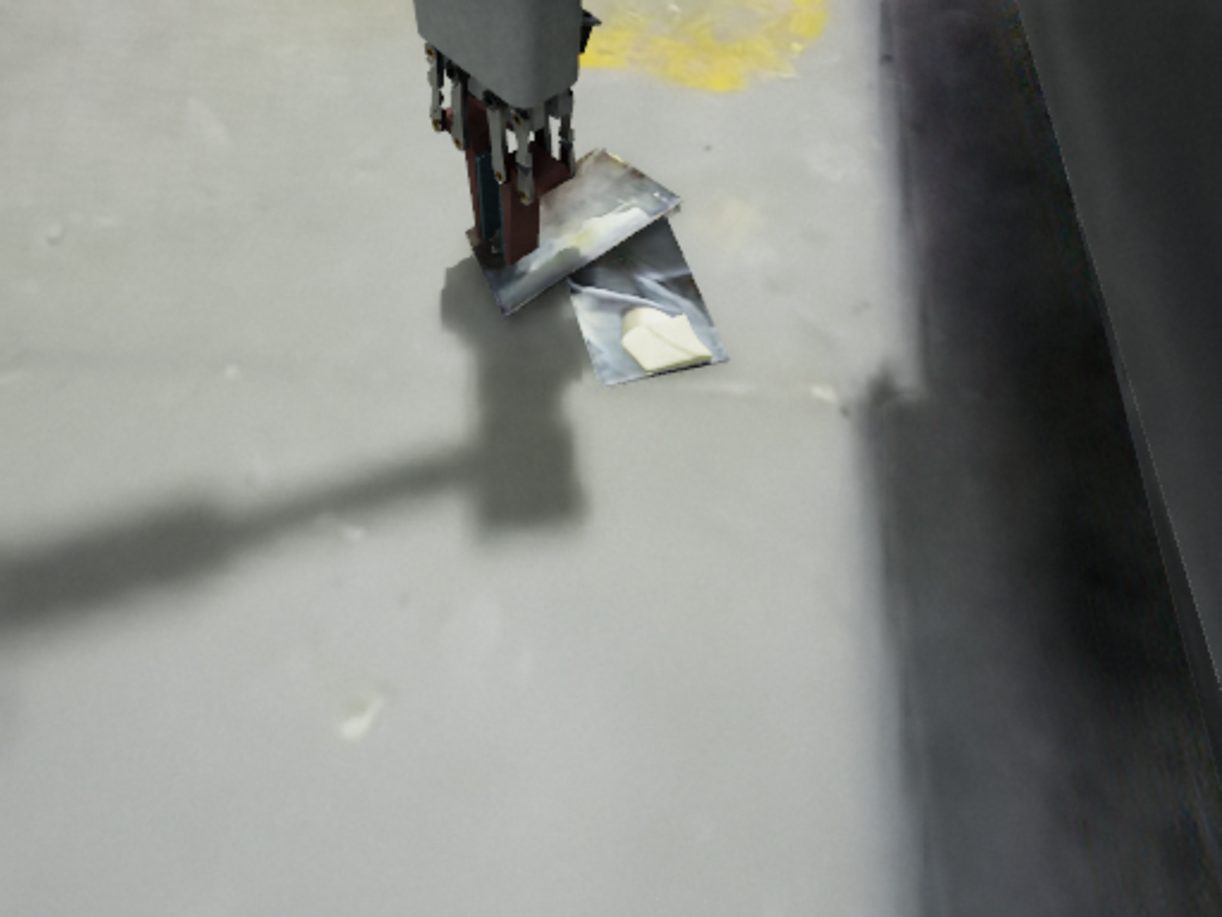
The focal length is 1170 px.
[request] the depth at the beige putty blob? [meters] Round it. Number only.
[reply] 0.63
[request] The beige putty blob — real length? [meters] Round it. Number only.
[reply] 0.04
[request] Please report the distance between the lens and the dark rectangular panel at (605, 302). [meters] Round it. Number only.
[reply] 0.66
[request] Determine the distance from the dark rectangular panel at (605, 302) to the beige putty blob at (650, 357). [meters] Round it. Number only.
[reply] 0.05
